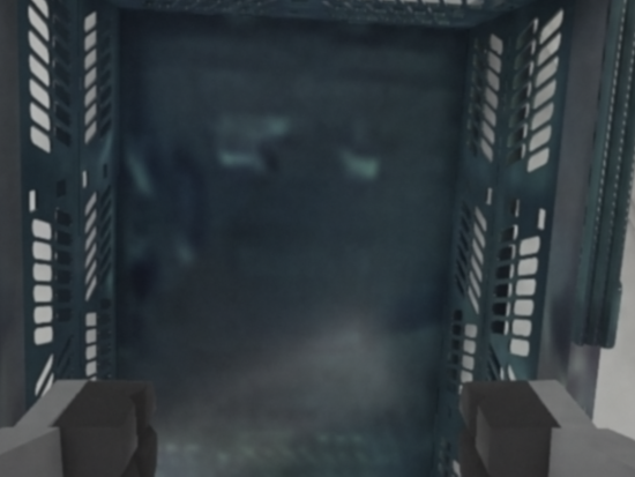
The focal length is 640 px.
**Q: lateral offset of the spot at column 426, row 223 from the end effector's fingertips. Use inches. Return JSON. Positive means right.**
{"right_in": 2.4}

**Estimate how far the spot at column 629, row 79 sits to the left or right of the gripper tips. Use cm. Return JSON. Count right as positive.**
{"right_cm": 9.2}

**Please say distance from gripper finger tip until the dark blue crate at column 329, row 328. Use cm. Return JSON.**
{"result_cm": 25.5}

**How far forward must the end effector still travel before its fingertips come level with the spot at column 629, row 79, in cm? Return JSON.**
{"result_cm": 9.1}

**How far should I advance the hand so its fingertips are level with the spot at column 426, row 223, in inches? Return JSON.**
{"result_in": 9.7}

